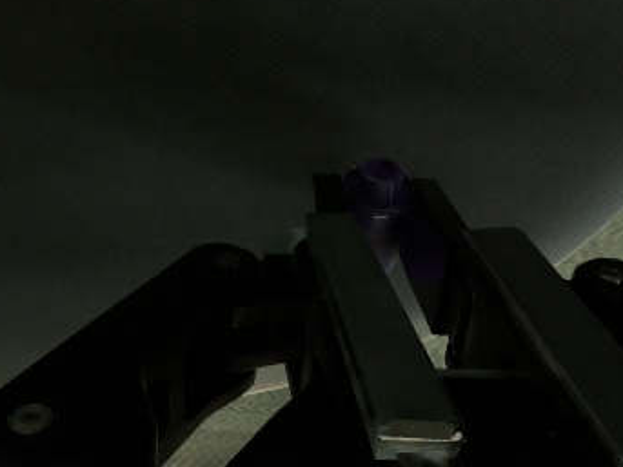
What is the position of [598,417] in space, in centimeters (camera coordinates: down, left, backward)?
(2.0, -3.2, -8.3)

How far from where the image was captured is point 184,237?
205mm

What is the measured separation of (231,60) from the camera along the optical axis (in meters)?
0.17

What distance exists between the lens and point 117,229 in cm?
20.1

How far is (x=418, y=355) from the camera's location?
0.295 ft

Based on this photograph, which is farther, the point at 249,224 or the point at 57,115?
the point at 249,224

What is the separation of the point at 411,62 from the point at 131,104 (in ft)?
0.23

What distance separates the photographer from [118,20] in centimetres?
15.7

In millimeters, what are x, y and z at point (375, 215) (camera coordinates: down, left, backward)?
(-4, -14, -161)

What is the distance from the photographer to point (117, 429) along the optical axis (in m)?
0.09

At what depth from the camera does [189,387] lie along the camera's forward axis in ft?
0.41

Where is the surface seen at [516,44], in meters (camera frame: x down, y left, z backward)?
(-0.045, -0.048, -0.168)

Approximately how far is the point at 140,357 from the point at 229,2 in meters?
0.09

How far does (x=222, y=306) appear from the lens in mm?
117

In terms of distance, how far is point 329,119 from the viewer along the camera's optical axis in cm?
18.0

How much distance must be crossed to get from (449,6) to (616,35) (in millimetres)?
40

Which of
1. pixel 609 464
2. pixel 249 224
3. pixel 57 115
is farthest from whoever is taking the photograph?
pixel 249 224

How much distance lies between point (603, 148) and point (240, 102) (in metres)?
0.10

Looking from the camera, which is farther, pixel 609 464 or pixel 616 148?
pixel 616 148

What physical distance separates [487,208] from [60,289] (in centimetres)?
13.3

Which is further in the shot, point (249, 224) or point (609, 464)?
point (249, 224)

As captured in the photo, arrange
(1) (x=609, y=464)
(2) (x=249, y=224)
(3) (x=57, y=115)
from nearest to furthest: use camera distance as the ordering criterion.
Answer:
(1) (x=609, y=464) → (3) (x=57, y=115) → (2) (x=249, y=224)

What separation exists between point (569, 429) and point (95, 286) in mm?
163
